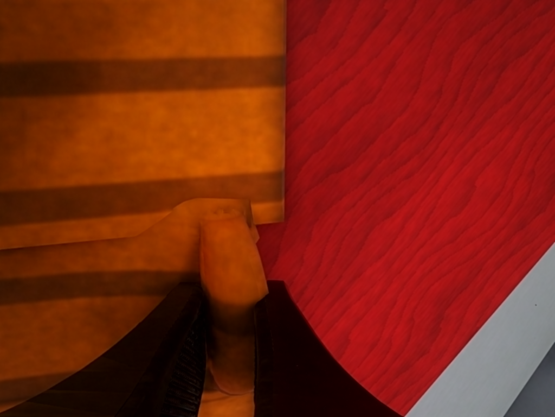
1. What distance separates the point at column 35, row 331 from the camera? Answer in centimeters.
13.0 cm
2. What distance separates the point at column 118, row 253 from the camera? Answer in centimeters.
12.6 cm
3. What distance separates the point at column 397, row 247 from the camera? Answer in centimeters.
17.4 cm
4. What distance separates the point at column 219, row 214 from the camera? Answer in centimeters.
12.3 cm
